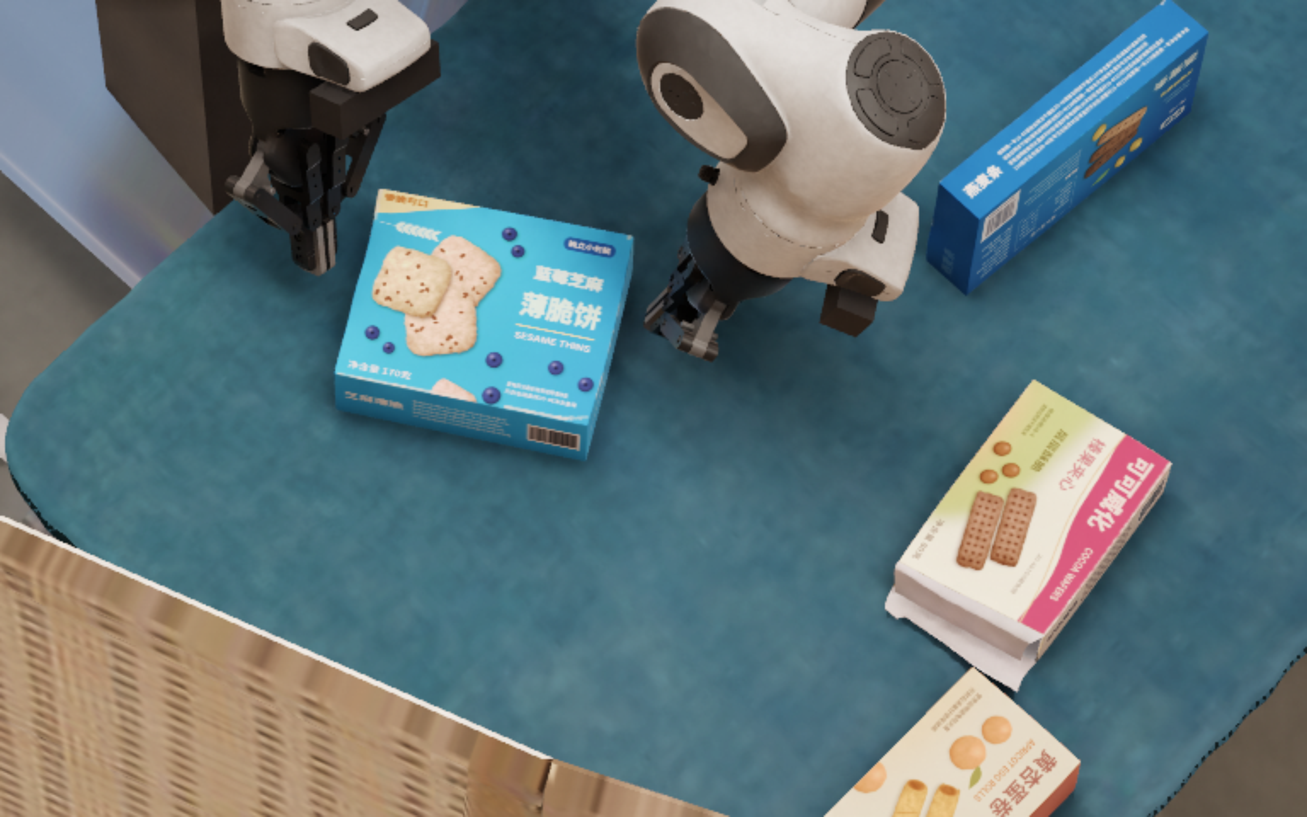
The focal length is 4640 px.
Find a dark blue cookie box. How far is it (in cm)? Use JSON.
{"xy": [1062, 147], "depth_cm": 295.2}
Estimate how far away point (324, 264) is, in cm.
294.8
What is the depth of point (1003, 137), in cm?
295.4
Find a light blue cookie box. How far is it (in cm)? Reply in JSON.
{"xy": [528, 351], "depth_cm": 292.3}
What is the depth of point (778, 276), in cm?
277.2
